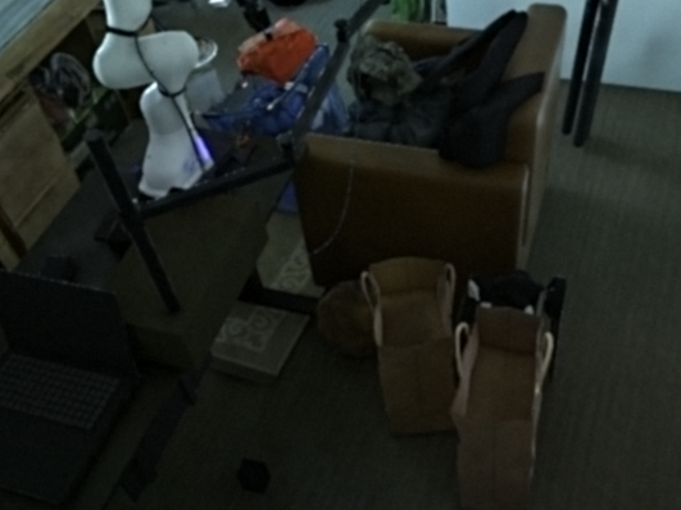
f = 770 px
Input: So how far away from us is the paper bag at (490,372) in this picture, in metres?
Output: 2.02
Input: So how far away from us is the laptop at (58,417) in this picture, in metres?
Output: 1.67
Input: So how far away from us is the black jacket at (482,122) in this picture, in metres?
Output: 1.98
